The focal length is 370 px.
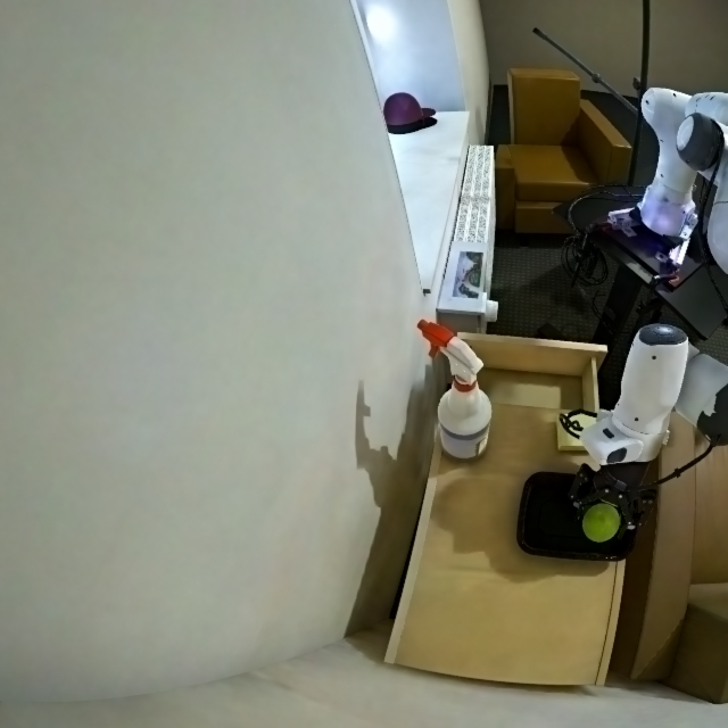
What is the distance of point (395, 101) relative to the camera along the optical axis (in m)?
1.29

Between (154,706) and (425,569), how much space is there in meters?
0.49

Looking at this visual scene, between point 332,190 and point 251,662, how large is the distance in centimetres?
56.8

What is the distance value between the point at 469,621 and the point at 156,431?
1.879 feet

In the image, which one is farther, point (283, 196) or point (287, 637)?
point (287, 637)

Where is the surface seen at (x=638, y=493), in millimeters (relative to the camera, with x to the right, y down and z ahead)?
(416, 195, 437)

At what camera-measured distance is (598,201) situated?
0.96 meters

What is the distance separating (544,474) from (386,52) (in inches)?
68.93

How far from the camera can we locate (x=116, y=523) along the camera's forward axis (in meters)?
0.19

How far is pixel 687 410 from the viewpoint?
1.211 feet

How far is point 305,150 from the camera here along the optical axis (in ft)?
1.11

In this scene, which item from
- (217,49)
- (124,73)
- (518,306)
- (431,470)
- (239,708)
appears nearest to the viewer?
(124,73)

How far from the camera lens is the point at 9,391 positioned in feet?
0.40

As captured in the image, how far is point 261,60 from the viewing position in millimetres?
246

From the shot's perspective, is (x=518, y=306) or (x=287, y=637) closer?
(x=287, y=637)

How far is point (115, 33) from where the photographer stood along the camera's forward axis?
123mm

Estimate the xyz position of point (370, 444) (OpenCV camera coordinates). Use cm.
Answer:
(1.1, 13.8, 63.4)
